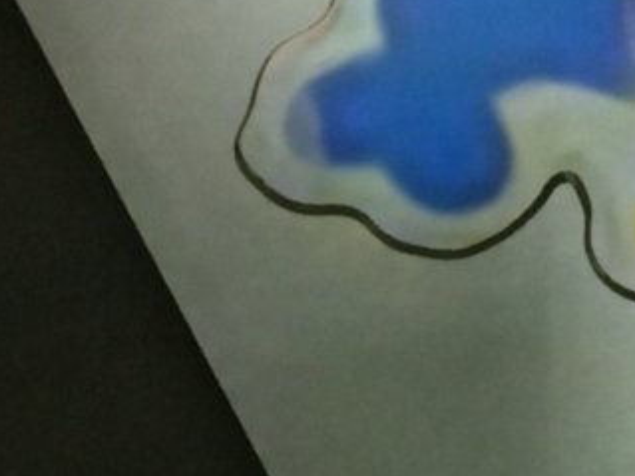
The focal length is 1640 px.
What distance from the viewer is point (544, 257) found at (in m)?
0.146

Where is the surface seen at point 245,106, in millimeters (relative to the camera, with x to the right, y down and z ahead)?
(-6, -11, 135)

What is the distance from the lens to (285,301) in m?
0.143

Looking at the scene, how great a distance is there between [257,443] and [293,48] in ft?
0.122

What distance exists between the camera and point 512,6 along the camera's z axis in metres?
0.135

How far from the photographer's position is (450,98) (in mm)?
138

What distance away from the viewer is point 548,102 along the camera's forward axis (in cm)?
13.9

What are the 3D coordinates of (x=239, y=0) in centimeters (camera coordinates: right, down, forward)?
(-0.6, -1.9, 13.2)

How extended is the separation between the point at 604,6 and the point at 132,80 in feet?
0.131

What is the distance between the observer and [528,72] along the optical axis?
0.453 ft

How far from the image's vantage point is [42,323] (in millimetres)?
149

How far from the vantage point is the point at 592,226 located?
0.145 m

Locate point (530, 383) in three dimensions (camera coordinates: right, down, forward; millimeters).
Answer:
(19, 13, 151)

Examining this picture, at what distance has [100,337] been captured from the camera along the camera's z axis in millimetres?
151
